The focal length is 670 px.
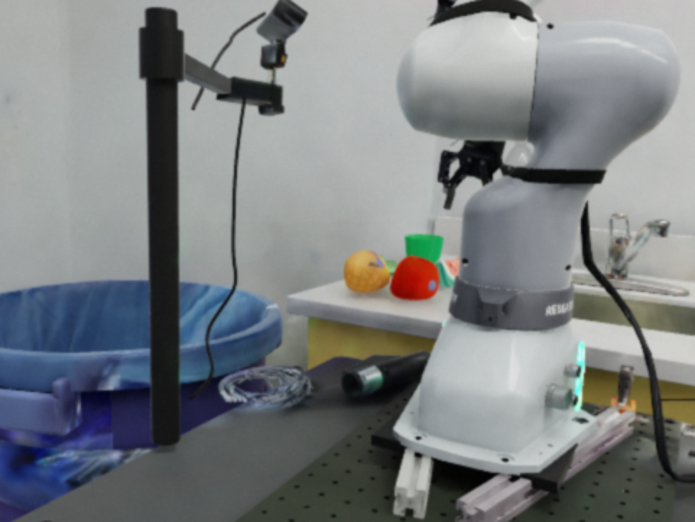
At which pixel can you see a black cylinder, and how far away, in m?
(374, 382), 0.862 m

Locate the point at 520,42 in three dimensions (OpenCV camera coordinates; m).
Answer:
(0.154, -0.195, 0.622)

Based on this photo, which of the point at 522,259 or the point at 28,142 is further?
the point at 28,142

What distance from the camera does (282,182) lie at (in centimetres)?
157.8

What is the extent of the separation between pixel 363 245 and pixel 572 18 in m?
0.669

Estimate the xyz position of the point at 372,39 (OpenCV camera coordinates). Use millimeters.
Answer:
(55, -508, 1579)

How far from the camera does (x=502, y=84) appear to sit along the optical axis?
2.042 feet

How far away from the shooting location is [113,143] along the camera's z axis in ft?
4.796

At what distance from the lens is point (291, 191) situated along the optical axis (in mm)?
1587

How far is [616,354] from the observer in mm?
897

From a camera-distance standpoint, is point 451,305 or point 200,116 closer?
point 451,305

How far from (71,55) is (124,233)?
0.392 m

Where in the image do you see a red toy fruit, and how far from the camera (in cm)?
(412, 279), 112.5 cm

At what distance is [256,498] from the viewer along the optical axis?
59.8 cm

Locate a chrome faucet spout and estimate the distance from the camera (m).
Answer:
[645,233], 1.188 m

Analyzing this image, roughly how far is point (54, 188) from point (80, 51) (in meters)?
0.296

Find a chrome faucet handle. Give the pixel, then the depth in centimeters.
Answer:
(617, 247), 130.4 centimeters

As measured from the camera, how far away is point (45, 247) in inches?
55.68

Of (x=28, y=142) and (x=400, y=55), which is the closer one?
(x=28, y=142)

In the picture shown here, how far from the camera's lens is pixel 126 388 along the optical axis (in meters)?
0.878

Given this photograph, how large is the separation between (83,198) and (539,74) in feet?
3.728
